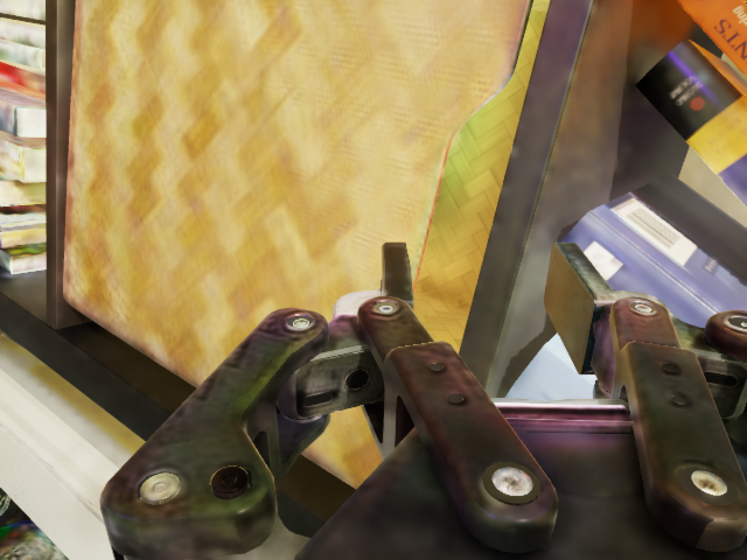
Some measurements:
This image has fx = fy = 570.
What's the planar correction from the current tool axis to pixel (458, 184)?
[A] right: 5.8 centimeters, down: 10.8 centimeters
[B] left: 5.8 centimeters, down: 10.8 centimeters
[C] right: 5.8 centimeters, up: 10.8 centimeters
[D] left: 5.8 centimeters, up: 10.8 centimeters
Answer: A
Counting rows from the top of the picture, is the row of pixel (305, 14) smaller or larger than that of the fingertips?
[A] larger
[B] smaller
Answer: B
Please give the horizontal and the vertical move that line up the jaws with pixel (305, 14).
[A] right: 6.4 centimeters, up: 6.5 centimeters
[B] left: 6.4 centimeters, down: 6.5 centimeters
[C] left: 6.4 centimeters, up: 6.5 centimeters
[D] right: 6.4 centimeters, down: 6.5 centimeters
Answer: C
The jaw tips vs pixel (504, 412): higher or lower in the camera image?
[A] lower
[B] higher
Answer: B
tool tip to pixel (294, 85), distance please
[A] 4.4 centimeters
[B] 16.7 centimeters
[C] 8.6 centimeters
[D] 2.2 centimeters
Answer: B
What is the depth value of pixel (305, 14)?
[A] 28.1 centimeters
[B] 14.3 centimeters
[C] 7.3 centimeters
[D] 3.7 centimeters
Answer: A
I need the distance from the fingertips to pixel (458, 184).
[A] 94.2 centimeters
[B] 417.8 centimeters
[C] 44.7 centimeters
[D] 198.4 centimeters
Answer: C
